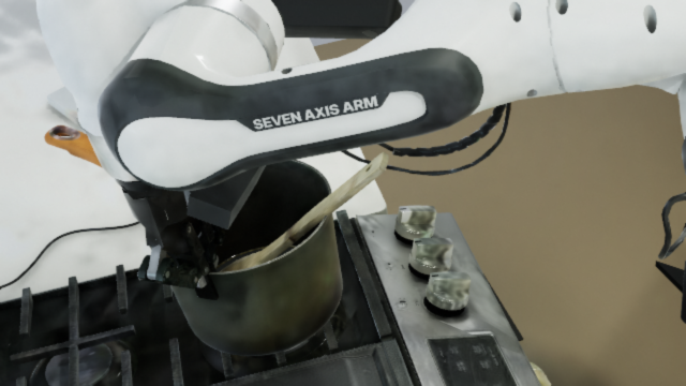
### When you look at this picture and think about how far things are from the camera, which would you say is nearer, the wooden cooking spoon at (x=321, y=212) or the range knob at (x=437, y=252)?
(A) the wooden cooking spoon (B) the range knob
(A) the wooden cooking spoon

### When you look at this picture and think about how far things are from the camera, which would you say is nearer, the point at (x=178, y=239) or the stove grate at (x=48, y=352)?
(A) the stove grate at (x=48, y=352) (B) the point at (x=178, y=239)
(B) the point at (x=178, y=239)

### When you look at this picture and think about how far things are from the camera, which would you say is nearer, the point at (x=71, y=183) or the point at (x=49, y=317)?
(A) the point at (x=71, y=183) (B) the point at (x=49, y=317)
(B) the point at (x=49, y=317)

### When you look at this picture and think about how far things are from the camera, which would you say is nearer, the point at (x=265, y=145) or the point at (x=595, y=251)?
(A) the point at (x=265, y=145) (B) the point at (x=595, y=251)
(A) the point at (x=265, y=145)

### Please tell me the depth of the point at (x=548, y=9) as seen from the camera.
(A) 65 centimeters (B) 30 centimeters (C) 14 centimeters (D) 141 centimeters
(A) 65 centimeters

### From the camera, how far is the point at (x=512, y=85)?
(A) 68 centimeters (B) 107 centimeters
(A) 68 centimeters

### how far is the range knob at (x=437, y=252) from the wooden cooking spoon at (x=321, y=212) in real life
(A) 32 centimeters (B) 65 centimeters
(A) 32 centimeters

